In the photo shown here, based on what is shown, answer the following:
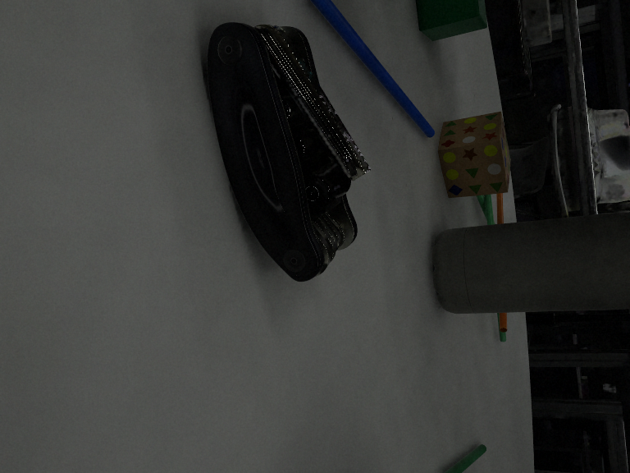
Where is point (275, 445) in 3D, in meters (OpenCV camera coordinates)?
(-0.015, 0.077, 0.202)

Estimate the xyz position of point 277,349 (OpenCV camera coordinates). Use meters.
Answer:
(-0.014, 0.043, 0.210)

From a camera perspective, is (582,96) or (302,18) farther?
(582,96)

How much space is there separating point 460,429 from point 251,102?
393 mm

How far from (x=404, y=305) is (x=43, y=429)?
268mm

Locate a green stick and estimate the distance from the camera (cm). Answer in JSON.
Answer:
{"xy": [475, 455], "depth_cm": 48.5}

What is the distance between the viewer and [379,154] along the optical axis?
34.2cm

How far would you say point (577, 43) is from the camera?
6.012 ft

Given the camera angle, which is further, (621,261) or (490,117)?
(490,117)

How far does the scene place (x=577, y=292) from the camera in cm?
38.7

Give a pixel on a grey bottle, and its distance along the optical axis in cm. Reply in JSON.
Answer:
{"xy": [461, 273], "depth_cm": 41.6}

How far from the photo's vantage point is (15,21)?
0.397ft

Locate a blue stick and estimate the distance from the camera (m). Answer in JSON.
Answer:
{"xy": [365, 57], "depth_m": 0.318}

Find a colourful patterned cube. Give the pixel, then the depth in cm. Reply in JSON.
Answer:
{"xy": [462, 163], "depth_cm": 48.8}

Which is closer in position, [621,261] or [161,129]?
[161,129]

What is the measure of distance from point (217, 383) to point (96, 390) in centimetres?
4.9

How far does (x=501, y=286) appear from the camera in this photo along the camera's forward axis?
1.330 ft

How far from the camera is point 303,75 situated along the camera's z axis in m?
0.191

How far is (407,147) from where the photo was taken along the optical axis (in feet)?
1.317

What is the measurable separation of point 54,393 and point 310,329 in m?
0.127

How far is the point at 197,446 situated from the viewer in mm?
163
